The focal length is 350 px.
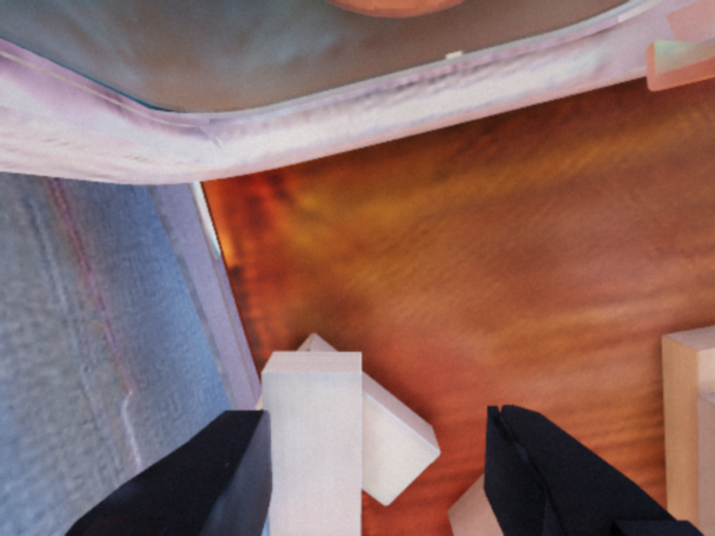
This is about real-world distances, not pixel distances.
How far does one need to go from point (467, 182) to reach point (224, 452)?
10.5cm

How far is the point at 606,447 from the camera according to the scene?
139mm

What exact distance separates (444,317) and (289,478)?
0.243ft

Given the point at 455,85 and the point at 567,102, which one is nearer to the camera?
the point at 455,85

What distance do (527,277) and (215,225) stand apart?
0.113 metres

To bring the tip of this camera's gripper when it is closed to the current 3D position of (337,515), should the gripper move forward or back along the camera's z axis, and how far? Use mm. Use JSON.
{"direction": "forward", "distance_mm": 22}

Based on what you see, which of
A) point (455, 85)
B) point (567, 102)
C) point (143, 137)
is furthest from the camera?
point (567, 102)

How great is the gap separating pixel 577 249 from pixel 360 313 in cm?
8.1

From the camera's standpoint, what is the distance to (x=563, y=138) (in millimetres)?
117

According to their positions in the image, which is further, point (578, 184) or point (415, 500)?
point (415, 500)

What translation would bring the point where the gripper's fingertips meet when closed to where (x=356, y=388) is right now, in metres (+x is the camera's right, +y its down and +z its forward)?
(-0.005, -0.007, 0.014)

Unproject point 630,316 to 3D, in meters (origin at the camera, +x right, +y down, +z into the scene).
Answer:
(0.102, 0.018, 0.129)

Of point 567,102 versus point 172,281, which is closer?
point 567,102

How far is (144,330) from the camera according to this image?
27.4 cm

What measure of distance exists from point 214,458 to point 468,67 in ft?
0.318

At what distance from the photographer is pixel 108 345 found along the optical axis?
0.240m

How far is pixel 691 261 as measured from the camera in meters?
0.125

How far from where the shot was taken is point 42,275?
20.3 centimetres

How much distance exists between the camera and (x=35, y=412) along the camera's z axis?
19.1 centimetres

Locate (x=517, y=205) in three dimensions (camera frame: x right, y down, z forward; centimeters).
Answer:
(5.6, -2.2, 12.1)

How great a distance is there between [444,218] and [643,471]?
0.133 m

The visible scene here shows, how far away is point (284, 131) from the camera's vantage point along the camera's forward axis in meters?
0.088

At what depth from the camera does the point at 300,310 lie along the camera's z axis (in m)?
0.128

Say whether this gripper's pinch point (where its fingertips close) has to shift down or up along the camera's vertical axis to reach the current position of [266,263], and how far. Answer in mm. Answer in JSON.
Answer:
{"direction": "up", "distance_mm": 44}

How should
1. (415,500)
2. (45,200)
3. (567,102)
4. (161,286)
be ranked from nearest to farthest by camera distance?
(567,102)
(415,500)
(45,200)
(161,286)

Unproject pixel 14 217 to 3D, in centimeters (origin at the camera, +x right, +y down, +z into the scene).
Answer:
(-18.9, -2.8, 19.1)

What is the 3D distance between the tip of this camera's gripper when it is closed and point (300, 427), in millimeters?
28
